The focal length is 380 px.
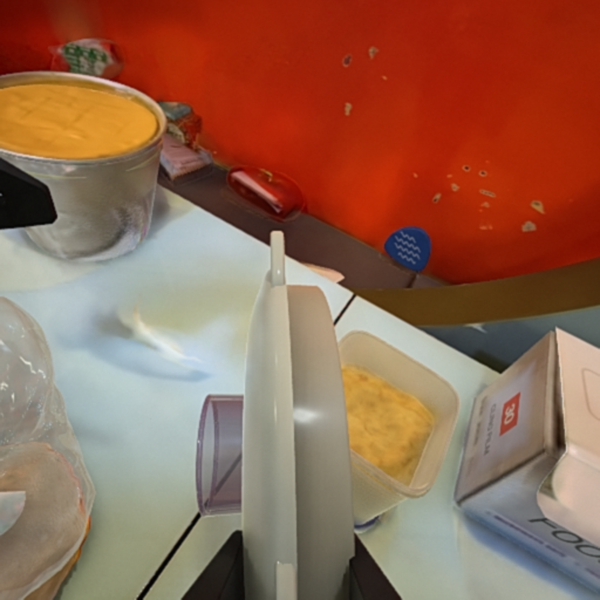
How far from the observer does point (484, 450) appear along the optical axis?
0.36 metres

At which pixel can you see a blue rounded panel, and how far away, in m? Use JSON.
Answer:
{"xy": [413, 239], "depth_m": 1.350}

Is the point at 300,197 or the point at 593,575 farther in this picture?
the point at 300,197

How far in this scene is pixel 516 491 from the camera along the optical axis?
1.034 feet

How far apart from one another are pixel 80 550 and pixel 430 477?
26.1cm

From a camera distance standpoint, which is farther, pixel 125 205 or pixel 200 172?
pixel 200 172

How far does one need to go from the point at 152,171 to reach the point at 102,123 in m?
0.07

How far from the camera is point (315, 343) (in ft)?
0.34

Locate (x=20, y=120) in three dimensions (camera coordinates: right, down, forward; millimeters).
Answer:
(-294, -189, 402)

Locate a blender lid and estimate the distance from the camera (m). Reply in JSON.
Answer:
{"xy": [281, 536], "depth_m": 0.077}

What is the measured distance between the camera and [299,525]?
0.08 meters

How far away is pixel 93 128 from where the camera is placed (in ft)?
1.37

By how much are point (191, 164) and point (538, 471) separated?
152.2cm

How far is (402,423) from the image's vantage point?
325 millimetres

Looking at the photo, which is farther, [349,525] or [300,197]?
[300,197]

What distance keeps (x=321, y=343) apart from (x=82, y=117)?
464 mm

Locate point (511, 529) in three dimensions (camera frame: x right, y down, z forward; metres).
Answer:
(0.194, 0.210, 0.350)

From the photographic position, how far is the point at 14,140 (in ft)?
1.24

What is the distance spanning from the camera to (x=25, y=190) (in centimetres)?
12.6
